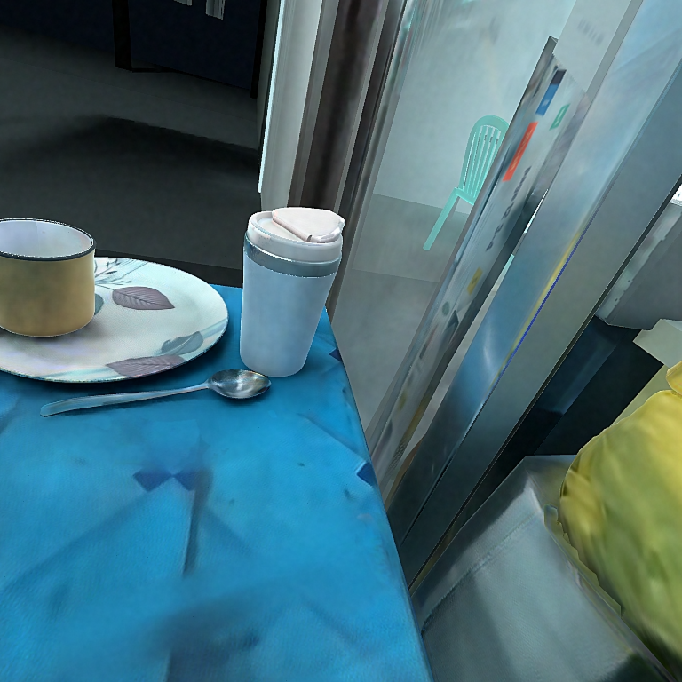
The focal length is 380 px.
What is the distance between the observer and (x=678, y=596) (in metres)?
0.21

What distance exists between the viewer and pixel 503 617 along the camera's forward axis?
34.1 centimetres

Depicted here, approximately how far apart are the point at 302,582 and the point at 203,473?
0.10 metres

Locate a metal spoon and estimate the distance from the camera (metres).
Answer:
(248, 386), 0.367 metres

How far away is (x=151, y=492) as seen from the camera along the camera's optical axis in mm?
261

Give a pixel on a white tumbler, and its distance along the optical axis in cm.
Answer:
(271,281), 32.3 cm

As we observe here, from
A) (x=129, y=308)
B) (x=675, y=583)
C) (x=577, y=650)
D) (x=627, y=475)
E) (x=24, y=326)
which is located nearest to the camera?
(x=675, y=583)

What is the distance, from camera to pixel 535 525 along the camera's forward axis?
32.2 cm

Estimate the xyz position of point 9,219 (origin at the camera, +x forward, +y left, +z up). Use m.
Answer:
(0.339, 0.294, 0.107)

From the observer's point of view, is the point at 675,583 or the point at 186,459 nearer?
the point at 675,583

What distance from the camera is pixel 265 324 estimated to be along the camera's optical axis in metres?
0.35

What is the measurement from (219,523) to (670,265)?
396mm

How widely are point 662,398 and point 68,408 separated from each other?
0.41 m

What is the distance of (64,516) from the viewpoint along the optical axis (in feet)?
0.77

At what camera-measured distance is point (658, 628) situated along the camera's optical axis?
0.724ft

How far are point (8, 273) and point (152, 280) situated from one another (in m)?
0.17

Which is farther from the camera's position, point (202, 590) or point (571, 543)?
point (571, 543)

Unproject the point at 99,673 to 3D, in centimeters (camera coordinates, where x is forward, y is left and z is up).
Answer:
(18.3, 11.5, -15.9)

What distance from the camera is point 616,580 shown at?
0.25 metres
